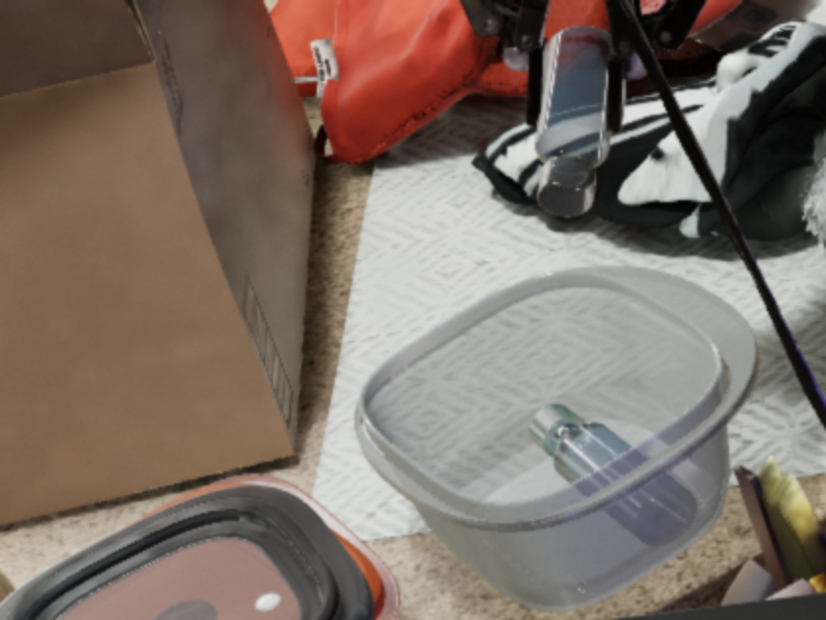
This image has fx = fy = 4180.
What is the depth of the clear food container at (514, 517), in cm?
195.7
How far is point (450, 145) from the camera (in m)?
2.33
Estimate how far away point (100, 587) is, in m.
1.98
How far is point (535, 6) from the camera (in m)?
1.89
